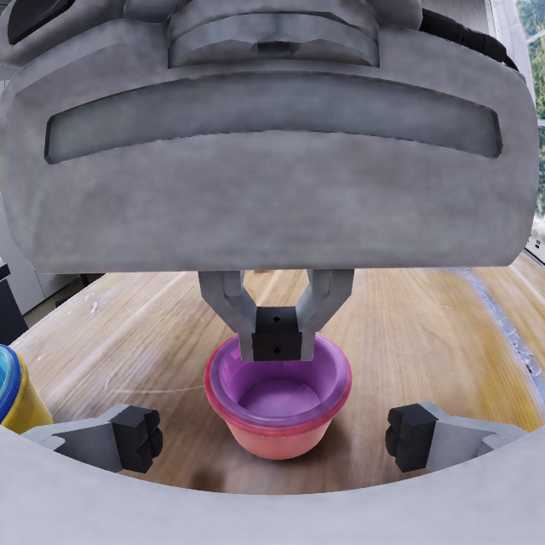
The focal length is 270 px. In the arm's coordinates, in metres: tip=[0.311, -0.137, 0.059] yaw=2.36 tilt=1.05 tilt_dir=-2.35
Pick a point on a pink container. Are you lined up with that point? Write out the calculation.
Pink container: pixel (276, 447)
Spot straight below the gripper: (275, 483)
Error right in the picture ≈ 0.001 m
Error up in the picture ≈ 0.010 m
Picture right, in the arm's axes = (cos(yaw), sin(yaw)) = (cos(2.36), sin(2.36)) = (-0.710, 0.704)
Picture up, in the arm's axes = (-sin(yaw), cos(yaw)) = (-0.704, -0.710)
Move = error right · picture right + error up · picture up = 0.001 · (-0.710, 0.704) + 0.010 · (-0.704, -0.710) = (-0.008, -0.006) m
Target = tip + move = (0.311, -0.137) + (-0.008, -0.006) = (0.303, -0.143) m
Distance to move = √((-0.008)² + (-0.006)²) = 0.010 m
Lined up (within 0.02 m)? 0.010 < 0.02, so yes
